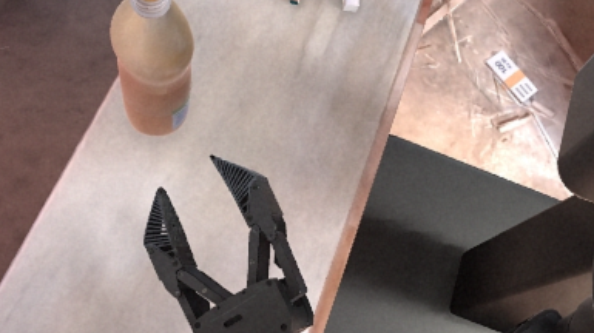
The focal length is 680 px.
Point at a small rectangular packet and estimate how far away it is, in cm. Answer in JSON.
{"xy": [525, 88], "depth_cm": 218.6}
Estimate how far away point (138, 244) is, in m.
0.847
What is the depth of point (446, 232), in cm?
158.4
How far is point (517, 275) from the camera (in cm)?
121.2
